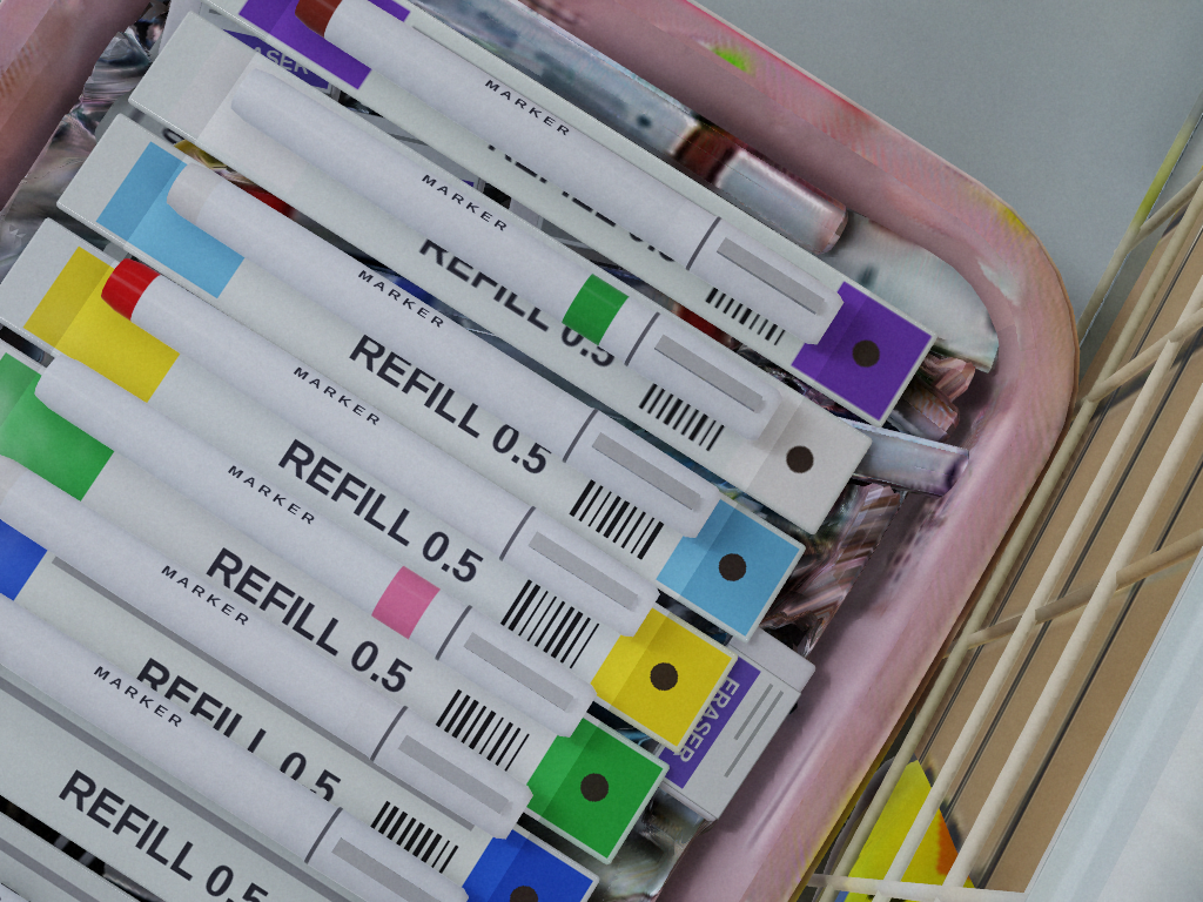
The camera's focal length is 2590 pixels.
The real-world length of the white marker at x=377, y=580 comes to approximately 9.8cm.
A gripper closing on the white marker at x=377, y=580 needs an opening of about 1.3cm.
